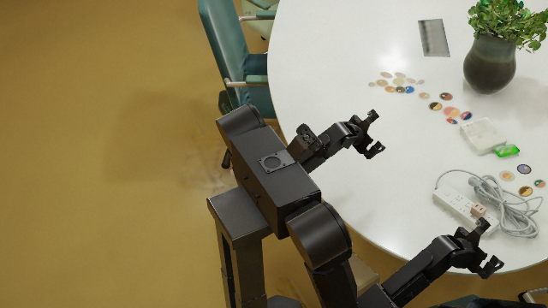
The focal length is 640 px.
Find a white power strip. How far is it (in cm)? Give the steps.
Pixel: (449, 201)
Endpoints: (451, 212), (464, 195)
Span in the image = sqrt((464 - 451)**2 + (212 - 195)**2) = 21 px
Real span ~ 7.5 cm
Distance = focal length * real span / span in the image = 640 * 7.5 / 21 = 228.6 cm
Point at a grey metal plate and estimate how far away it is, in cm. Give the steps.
Pixel: (434, 36)
Endpoints: (421, 41), (446, 36)
Span in the image = sqrt((446 - 421)**2 + (41 - 36)**2) = 25 px
Real span ~ 11.8 cm
Distance = focal length * real span / span in the image = 640 * 11.8 / 25 = 302.1 cm
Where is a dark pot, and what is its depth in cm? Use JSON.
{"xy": [485, 77], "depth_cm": 247.0}
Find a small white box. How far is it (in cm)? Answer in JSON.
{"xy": [486, 139], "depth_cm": 233.5}
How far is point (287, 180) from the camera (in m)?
1.469
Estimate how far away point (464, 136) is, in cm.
237.6
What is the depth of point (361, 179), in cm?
224.2
